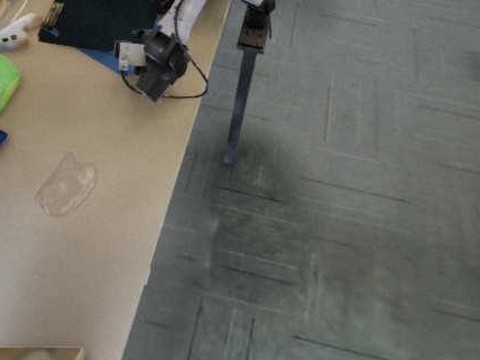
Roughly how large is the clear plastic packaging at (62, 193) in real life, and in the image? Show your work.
Real size ≈ 13.7 cm
Opposite edges: (48, 214), (85, 163)
Size in pixels = √((85 − 48)² + (214 − 163)²) = 63 px
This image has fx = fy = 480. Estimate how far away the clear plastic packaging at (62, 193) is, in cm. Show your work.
Distance from the camera = focal length × real size / size in pixels = 480 × 13.7 / 63 = 104.4 cm
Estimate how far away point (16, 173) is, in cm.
108.5
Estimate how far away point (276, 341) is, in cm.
162.5
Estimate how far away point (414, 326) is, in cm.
169.2
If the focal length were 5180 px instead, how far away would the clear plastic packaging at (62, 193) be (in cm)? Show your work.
Distance from the camera = focal length × real size / size in pixels = 5180 × 13.7 / 63 = 1126.4 cm
